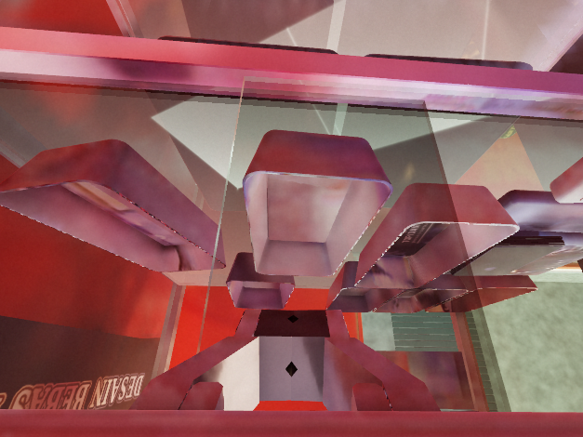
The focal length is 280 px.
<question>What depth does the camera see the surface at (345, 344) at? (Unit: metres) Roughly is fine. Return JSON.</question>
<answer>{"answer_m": 0.06}</answer>
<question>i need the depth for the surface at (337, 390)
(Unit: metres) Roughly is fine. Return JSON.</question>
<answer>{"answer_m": 0.06}</answer>
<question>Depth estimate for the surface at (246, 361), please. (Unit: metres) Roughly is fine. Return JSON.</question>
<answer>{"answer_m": 0.06}</answer>
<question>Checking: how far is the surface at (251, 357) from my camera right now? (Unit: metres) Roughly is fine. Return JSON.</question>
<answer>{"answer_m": 0.07}</answer>
